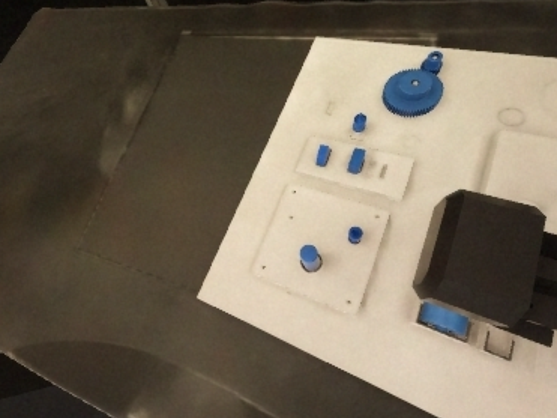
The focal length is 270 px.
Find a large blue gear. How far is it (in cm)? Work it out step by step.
Pixel: (431, 93)
Endpoints: (384, 85), (439, 99)
Span in pixels = √((439 − 384)² + (99 − 85)²) = 57 px
Physical span ≈ 6.1 cm
Depth = focal length × physical span / span in pixels = 270 × 6.1 / 57 = 28.9 cm
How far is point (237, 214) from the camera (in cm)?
32.2
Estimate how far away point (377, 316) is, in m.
0.25
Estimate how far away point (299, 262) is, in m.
0.28
